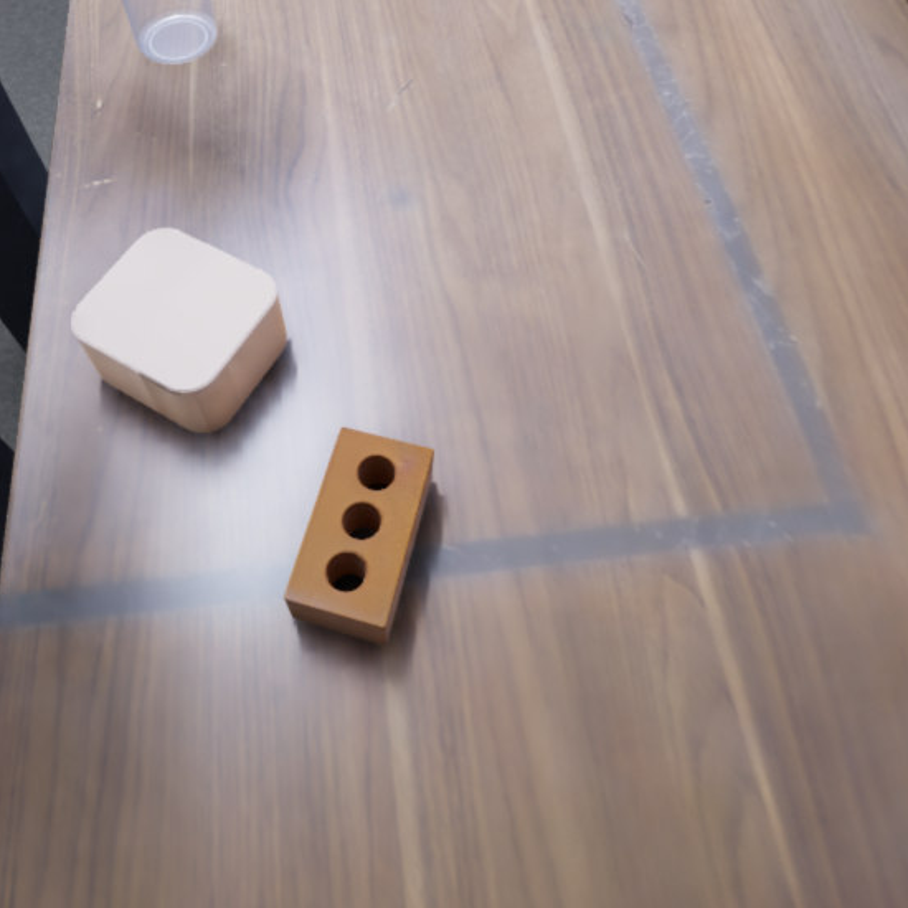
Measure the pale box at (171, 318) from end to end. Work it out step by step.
Physical span ≈ 11.5 cm
Opposite edges: (102, 278), (265, 373)
Apparent span = √((265 - 102)² + (373 - 278)²) = 189 px
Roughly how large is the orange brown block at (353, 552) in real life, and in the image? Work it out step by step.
Physical span ≈ 10.6 cm
Opposite edges: (332, 628), (387, 437)
Apparent span = √((387 - 332)² + (628 - 437)²) = 199 px
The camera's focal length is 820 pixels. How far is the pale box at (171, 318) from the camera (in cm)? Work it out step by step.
Distance from the camera = focal length × physical span / apparent span = 820 × 11.5 / 189 = 49.9 cm
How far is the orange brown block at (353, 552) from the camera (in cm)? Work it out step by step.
Distance from the camera = focal length × physical span / apparent span = 820 × 10.6 / 199 = 43.7 cm
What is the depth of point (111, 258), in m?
0.577
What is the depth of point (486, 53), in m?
0.655
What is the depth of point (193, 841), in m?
0.398
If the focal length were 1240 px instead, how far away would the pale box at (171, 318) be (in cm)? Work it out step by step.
Distance from the camera = focal length × physical span / apparent span = 1240 × 11.5 / 189 = 75.4 cm
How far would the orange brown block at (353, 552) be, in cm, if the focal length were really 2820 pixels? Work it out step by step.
Distance from the camera = focal length × physical span / apparent span = 2820 × 10.6 / 199 = 150.2 cm
